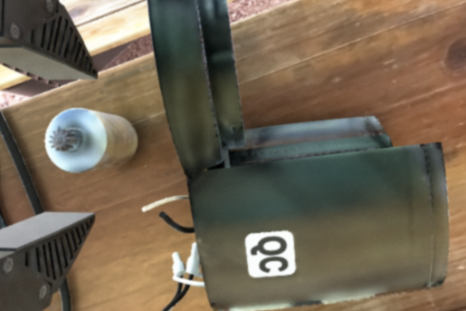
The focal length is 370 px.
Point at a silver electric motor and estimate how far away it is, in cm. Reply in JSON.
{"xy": [74, 140], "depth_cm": 19.7}
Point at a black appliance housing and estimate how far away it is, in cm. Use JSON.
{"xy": [274, 182], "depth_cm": 16.2}
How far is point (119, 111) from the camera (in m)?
0.26
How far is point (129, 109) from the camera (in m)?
0.26
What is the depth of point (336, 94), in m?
0.25
